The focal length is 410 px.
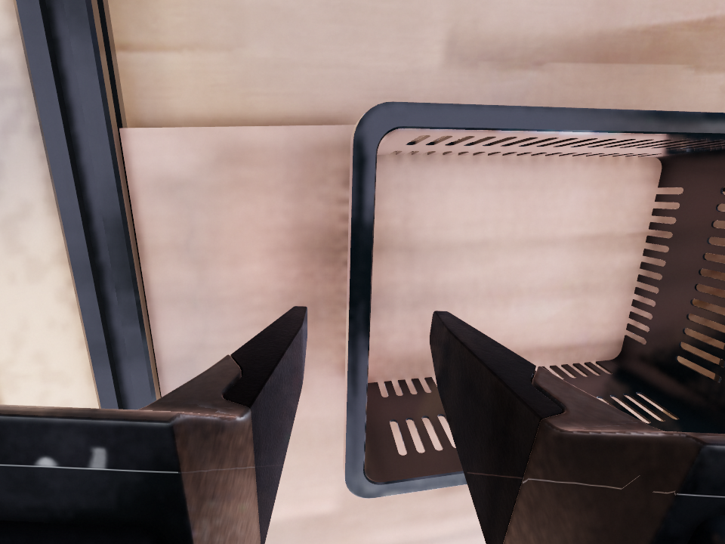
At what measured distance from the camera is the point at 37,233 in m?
0.124

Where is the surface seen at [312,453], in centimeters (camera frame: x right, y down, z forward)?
(-2.2, 7.8, 17.5)

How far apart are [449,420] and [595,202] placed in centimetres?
12.7

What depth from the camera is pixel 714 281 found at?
0.168m

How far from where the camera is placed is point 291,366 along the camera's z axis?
0.284ft

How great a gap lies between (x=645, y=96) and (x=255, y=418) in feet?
0.689

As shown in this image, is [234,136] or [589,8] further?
[589,8]

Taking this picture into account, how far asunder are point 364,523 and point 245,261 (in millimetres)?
138

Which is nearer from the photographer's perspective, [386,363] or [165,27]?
[165,27]

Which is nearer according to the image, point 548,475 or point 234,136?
point 548,475

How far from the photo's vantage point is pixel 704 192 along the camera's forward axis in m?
0.169

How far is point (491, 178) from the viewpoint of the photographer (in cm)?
16.2

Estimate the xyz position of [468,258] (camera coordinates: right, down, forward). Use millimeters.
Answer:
(42, -6, 169)

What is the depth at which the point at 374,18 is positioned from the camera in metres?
0.149

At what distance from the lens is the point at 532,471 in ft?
0.213

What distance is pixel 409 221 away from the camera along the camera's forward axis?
15.8 cm

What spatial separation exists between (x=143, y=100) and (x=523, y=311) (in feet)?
0.561
